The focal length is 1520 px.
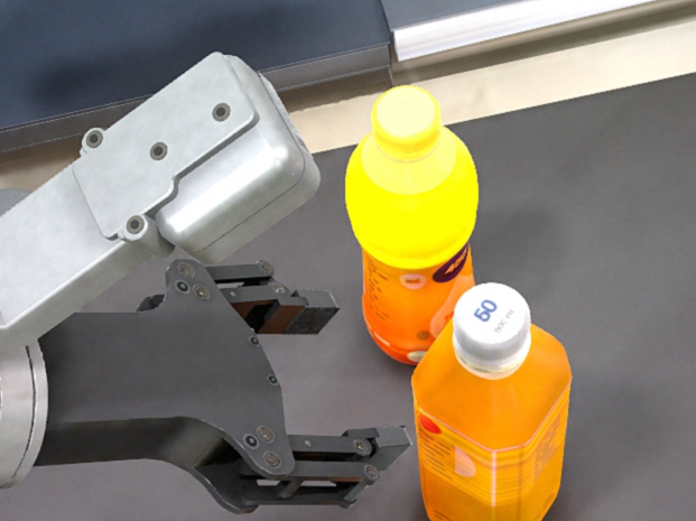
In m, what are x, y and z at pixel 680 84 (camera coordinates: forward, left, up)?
(0.941, -0.206, 0.109)

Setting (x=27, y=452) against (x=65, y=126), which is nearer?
(x=27, y=452)

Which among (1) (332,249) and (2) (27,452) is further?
(1) (332,249)

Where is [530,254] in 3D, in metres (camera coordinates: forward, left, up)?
(0.887, -0.107, 0.003)

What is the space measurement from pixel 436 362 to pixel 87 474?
0.261 m

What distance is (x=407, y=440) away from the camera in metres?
0.548

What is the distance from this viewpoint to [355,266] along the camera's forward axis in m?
0.893

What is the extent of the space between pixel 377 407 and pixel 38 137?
3.378 ft

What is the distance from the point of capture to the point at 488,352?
0.630 meters

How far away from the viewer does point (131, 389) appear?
483 mm

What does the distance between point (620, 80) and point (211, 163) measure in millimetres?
1528

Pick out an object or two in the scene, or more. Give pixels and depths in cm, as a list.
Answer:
- white capped juice bottle [513, 482]: 70.2 cm

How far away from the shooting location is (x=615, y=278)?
2.871 ft

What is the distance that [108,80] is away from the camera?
70.38 inches

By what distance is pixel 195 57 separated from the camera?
1.792 meters

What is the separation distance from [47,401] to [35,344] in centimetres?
1.8

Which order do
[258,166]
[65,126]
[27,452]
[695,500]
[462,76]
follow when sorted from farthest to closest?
[462,76] > [65,126] > [695,500] > [27,452] > [258,166]

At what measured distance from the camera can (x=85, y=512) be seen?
82.7cm
